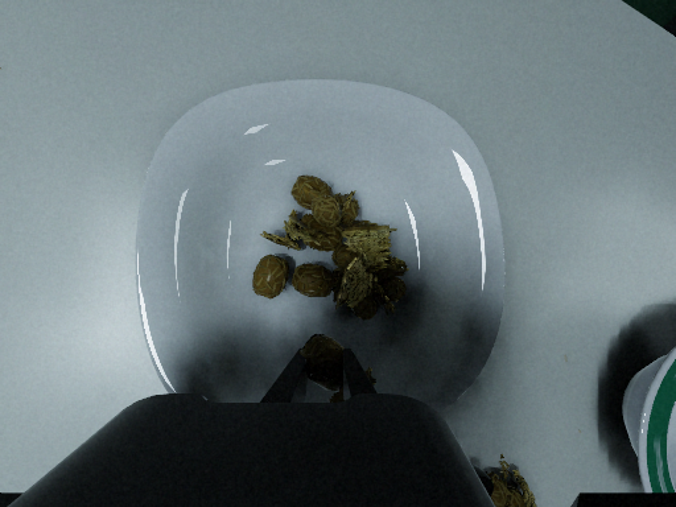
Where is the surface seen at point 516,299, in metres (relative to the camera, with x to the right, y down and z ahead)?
(0.142, 0.036, 0.224)

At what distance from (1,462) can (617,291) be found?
1.477ft

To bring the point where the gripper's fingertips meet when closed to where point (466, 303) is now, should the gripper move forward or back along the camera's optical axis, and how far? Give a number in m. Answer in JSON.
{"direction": "forward", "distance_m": 0.039}

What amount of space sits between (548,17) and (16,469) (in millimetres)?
492

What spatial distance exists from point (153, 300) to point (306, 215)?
0.098 meters

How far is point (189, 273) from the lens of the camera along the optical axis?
0.160 meters

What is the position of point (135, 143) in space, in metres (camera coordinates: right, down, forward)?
(-0.130, -0.071, 0.182)

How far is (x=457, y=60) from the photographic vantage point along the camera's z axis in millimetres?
220

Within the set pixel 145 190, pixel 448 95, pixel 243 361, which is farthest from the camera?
pixel 448 95

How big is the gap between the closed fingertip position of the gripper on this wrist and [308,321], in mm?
51

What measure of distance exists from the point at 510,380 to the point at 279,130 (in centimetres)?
24.9

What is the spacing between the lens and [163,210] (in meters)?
0.151

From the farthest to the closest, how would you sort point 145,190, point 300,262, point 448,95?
point 448,95 → point 300,262 → point 145,190

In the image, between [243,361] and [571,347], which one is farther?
[571,347]

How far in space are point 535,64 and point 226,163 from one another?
256mm

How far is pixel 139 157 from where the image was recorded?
7.18 inches

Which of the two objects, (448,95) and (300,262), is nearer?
(300,262)

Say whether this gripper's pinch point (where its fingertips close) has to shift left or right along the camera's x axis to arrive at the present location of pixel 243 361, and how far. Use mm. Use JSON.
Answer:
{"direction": "left", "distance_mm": 49}

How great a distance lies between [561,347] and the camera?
0.230 metres

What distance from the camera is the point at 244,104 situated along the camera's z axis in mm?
158

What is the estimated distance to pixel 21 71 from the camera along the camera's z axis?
0.173 metres

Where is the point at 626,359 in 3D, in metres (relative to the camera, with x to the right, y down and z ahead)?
(0.244, 0.090, 0.240)

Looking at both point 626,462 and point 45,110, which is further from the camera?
point 626,462

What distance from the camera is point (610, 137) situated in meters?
0.241

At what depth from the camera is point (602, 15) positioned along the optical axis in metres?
0.242

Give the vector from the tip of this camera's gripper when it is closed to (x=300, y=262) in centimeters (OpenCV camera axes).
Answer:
(-1.8, -4.6, 4.9)

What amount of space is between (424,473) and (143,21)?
0.882 feet
